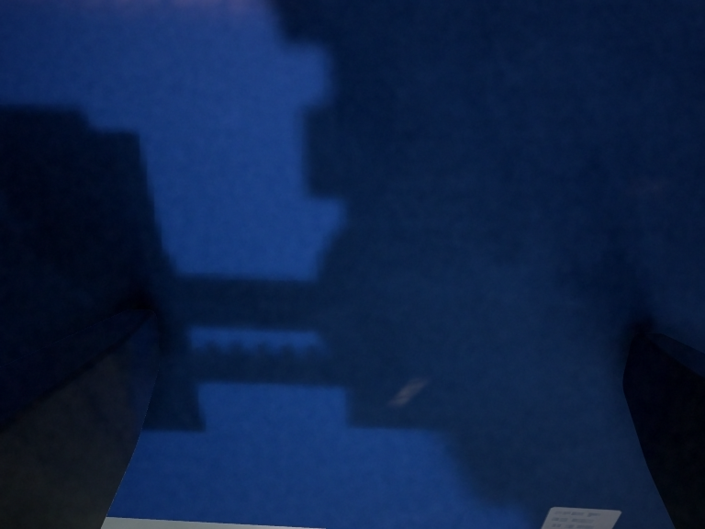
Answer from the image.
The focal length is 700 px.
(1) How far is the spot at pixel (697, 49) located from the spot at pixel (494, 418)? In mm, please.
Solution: roughly 70 mm
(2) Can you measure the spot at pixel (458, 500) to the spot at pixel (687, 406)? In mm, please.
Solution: Around 62 mm, point to point.
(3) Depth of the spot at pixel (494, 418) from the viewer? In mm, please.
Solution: 126 mm or so.
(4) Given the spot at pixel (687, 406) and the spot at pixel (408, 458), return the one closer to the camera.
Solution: The closer one is the spot at pixel (687, 406).
